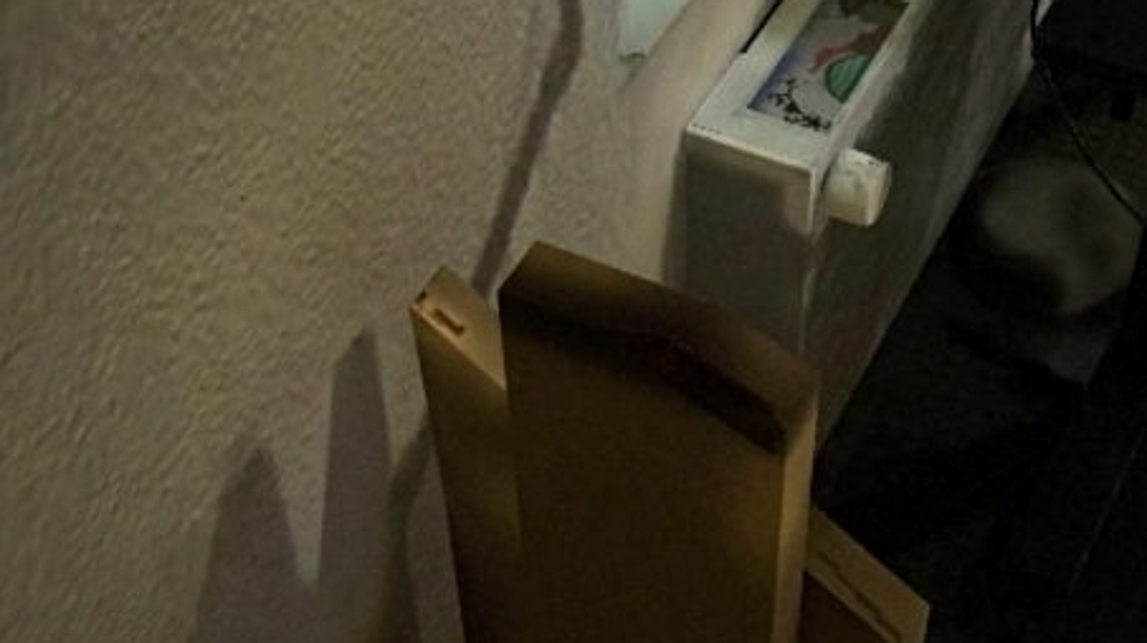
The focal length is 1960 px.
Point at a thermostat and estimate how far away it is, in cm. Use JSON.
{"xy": [859, 173], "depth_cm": 168.4}
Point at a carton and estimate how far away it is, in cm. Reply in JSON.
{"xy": [603, 416], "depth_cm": 111.2}
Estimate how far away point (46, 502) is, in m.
1.008
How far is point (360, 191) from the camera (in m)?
1.201
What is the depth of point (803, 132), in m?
1.696
